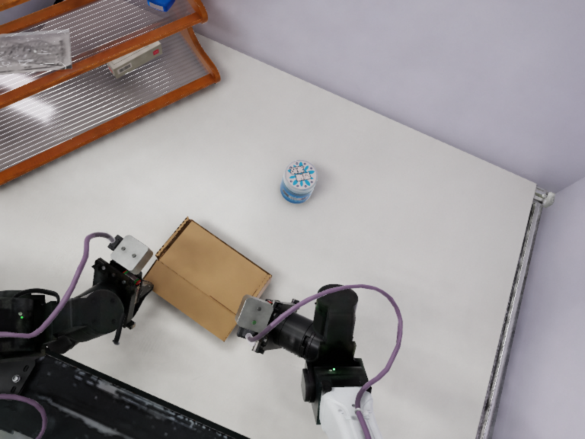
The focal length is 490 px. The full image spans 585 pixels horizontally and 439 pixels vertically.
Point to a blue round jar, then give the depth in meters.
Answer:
(303,197), 0.938 meters

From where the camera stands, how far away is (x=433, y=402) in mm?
884

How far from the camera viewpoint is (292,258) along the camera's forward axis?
0.93 meters

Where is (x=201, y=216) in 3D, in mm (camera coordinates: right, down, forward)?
(-175, -7, 936)

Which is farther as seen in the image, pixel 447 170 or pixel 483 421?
pixel 447 170

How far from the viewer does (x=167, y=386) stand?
82.9 centimetres

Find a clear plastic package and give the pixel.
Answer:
(49, 47)

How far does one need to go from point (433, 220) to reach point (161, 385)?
0.61 meters

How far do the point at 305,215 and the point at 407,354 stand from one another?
0.33m

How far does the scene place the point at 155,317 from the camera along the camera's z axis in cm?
86.3

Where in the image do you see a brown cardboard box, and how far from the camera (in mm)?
(194, 290), 840 mm

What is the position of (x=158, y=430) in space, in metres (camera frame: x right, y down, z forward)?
(-0.221, 0.350, 0.804)

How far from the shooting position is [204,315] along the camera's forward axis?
0.84m

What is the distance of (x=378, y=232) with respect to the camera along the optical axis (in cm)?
97.8

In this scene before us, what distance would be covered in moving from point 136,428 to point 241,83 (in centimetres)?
69.7

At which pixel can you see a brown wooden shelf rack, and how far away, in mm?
(70, 106), 945 mm

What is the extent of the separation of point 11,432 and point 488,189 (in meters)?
1.00

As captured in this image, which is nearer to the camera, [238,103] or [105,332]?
[105,332]

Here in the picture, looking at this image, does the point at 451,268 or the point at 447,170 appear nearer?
the point at 451,268

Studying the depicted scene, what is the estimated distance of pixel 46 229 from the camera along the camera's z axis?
34.85 inches

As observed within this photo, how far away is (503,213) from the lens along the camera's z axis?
1.03 meters
